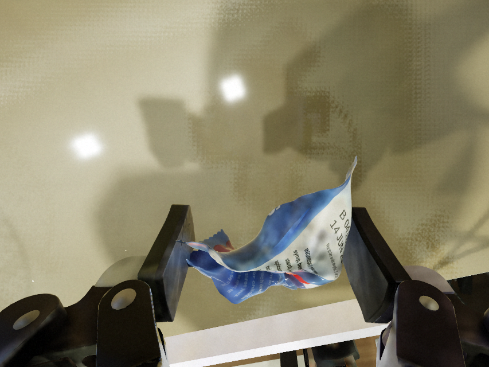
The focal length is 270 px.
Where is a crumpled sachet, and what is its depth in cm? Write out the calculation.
Pixel: (313, 255)
Edge pixels: (271, 210), (308, 288)
Size in the image = sqrt((308 - 271)^2 + (288 - 210)^2) = 86 px
Actual size ≈ 2.8 cm
Depth = focal length * actual size / size in the image = 270 * 2.8 / 86 = 8.8 cm
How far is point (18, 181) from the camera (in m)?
0.157
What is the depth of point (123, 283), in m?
0.070
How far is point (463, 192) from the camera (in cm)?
16.1
